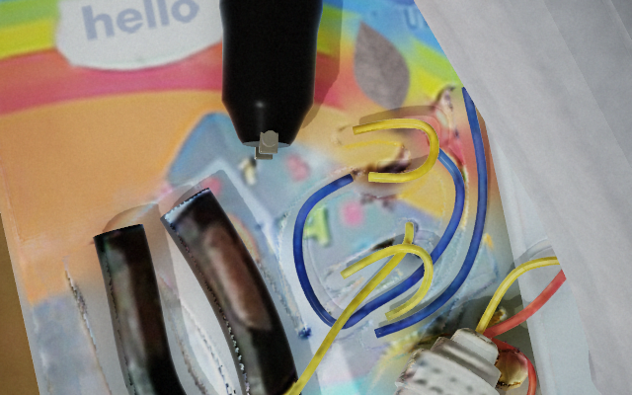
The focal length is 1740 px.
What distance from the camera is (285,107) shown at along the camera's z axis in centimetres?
56.8

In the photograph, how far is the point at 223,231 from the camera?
57.7 centimetres

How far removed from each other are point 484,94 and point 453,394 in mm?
273

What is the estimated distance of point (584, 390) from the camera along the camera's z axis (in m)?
0.577

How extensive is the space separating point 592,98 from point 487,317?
0.313 metres

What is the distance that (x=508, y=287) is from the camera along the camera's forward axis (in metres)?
0.571

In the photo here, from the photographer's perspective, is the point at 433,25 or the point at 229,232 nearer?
the point at 433,25

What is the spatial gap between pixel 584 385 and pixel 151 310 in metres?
0.146

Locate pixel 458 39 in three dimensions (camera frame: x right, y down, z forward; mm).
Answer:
(23, -26, 284)

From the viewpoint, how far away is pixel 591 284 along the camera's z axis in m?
0.321

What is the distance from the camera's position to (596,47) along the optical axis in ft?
0.855

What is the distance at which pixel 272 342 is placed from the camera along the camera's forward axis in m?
0.573

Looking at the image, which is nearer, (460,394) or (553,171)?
(553,171)

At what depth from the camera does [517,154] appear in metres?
0.305

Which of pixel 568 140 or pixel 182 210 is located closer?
pixel 568 140

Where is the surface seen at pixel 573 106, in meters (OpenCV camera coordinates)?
(0.039, -0.014, 0.266)

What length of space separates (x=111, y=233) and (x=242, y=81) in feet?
0.219
